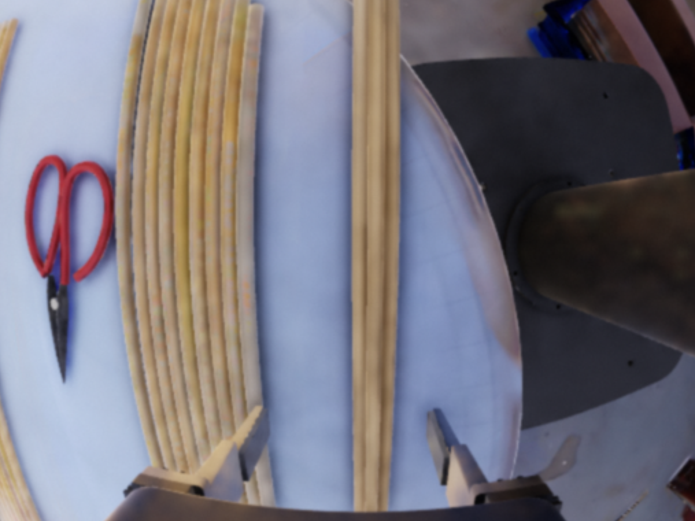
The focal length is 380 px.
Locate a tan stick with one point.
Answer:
[191, 76]

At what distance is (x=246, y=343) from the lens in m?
0.203

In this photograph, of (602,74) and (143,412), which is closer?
(143,412)

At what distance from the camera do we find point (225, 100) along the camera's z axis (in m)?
0.193

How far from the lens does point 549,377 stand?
1.682ft

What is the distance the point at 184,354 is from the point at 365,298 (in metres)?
0.112

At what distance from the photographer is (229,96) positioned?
0.629ft

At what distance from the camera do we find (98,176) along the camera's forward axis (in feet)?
0.656

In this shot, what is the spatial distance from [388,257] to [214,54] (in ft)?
0.512

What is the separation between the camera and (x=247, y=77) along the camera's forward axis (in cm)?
19.0

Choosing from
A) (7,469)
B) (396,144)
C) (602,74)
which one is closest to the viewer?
(396,144)

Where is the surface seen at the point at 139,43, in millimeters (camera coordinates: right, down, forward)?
(-137, -138, 192)

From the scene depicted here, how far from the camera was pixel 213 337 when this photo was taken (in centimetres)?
20.5

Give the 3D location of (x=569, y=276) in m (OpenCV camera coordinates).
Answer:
(0.231, 0.018, 0.349)

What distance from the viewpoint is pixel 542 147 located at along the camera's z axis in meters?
0.482

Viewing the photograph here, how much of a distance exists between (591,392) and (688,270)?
0.439 metres

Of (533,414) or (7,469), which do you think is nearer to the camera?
(7,469)

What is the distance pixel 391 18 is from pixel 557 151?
41.0 cm
